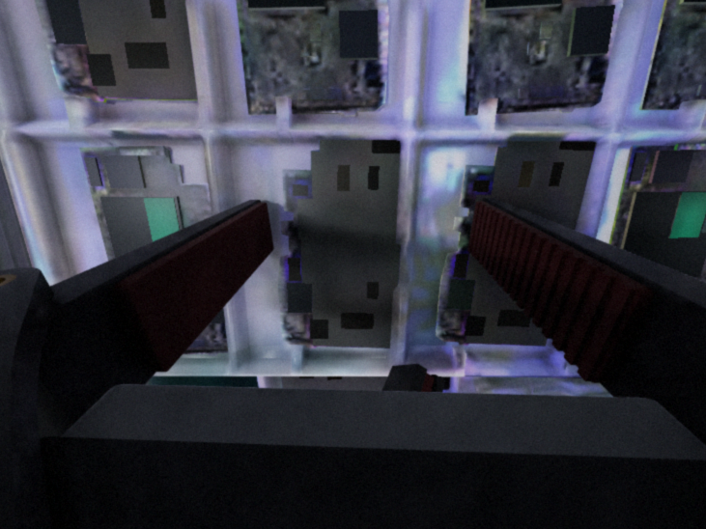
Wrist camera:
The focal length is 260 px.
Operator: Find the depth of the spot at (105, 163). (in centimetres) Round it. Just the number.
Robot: 11
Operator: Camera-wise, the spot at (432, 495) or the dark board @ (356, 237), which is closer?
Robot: spot at (432, 495)
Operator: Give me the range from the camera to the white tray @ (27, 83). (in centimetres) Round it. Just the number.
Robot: 10
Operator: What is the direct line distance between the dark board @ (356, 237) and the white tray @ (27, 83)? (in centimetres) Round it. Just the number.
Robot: 14
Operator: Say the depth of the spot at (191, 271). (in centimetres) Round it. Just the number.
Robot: 6
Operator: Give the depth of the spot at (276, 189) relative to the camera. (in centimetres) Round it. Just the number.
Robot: 11
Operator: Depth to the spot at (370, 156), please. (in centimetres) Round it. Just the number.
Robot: 11
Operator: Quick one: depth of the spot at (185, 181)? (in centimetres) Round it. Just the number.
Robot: 11
